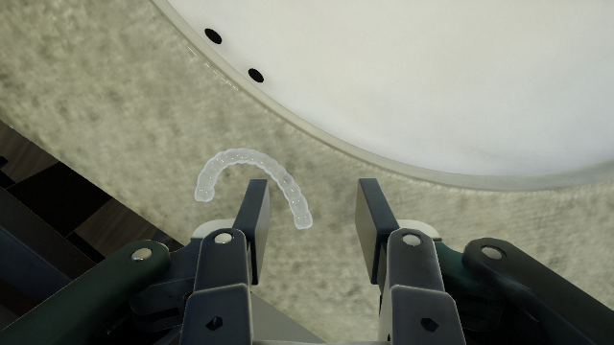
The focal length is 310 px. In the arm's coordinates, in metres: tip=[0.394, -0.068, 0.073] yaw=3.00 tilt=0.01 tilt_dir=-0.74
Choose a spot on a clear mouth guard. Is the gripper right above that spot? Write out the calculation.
Clear mouth guard: pixel (302, 213)
Where the gripper would land: (312, 161)
Offset right in the image ≈ -0.006 m
Offset up in the image ≈ -0.028 m
Image right, in the arm's axes = (cos(yaw), sin(yaw)) = (cos(3.00), sin(3.00)) = (-0.990, 0.141)
Image up, in the arm's axes = (-sin(yaw), cos(yaw)) = (-0.141, -0.990)
Move = offset right × image right + offset up × image up = -0.006 × (-0.990, 0.141) + (-0.028) × (-0.141, -0.990) = (0.010, 0.027) m
Target = tip + move = (0.394, -0.068) + (0.010, 0.027) = (0.404, -0.041) m
Distance to move = √(0.010² + 0.027²) = 0.029 m
Lined up (within 0.02 m)? 0.029 ≥ 0.02, so no
